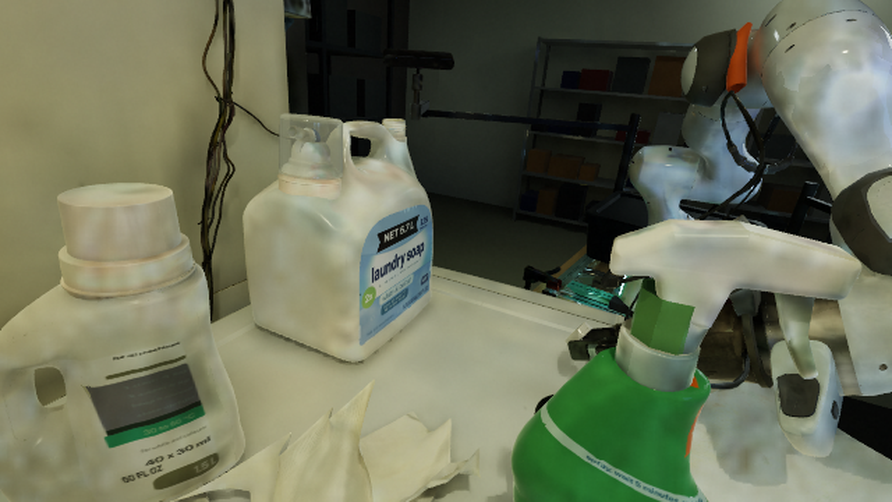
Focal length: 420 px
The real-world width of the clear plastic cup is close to 61 millimetres.
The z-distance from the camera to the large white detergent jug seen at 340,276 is 427 millimetres.
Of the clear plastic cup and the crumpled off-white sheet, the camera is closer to the crumpled off-white sheet.
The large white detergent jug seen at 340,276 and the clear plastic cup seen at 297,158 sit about 124 millimetres from each other.
